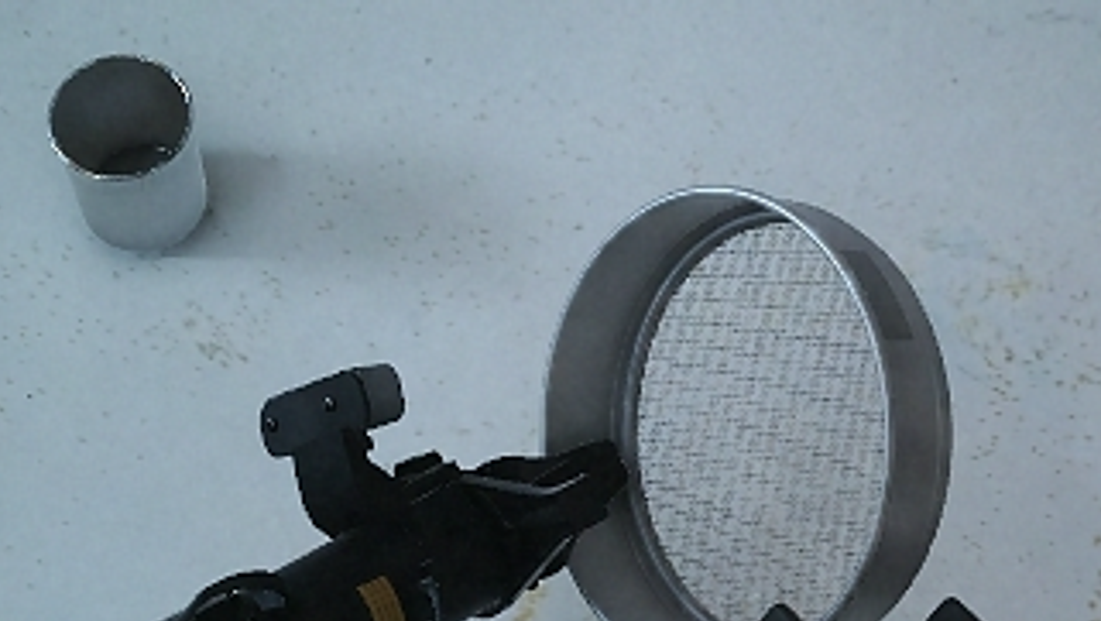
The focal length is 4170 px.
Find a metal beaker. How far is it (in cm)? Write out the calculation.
Location: (132, 159)
Edges: (111, 55), (140, 249)
Size in pixels = √((140 − 111)² + (249 − 55)²) = 196 px
True size ≈ 9.6 cm
Depth = focal length × true size ÷ size in pixels = 4170 × 9.6 ÷ 196 = 204.2 cm
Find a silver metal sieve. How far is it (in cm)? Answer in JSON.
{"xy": [649, 269], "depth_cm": 181.2}
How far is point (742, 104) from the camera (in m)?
2.084
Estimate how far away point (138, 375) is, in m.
2.018
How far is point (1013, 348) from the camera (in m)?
2.033
